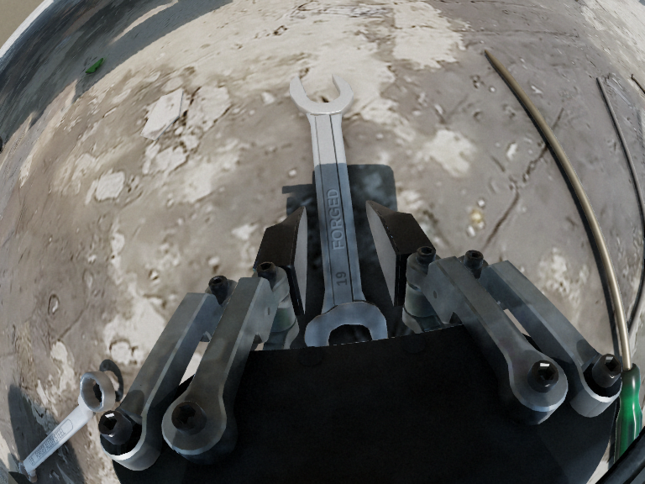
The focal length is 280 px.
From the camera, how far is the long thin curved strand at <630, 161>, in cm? 12.3 cm
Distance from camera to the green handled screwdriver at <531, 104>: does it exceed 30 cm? no
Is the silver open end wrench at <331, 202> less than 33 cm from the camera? yes
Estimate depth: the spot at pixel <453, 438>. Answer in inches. 1.2 in
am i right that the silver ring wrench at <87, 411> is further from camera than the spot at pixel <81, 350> no
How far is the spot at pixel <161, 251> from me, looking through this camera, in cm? 14.6 cm
